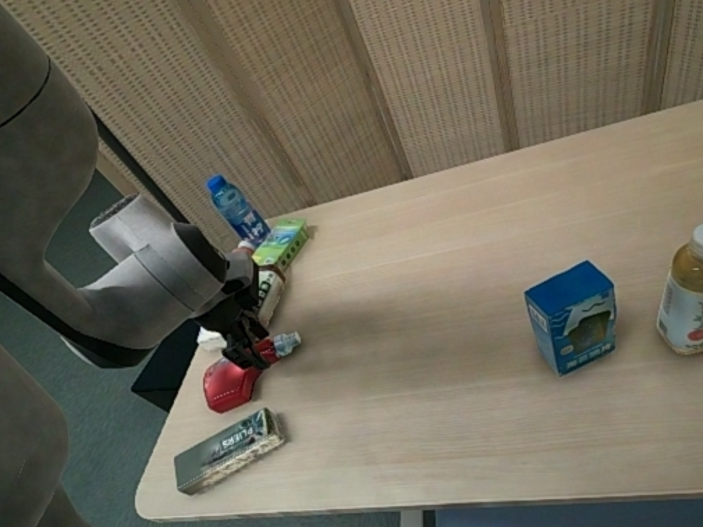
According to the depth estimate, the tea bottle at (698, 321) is 416 mm from the camera.
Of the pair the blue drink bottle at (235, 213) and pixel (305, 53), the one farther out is pixel (305, 53).
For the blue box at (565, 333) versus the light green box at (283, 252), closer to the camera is the blue box.
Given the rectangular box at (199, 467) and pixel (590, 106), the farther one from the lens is pixel (590, 106).
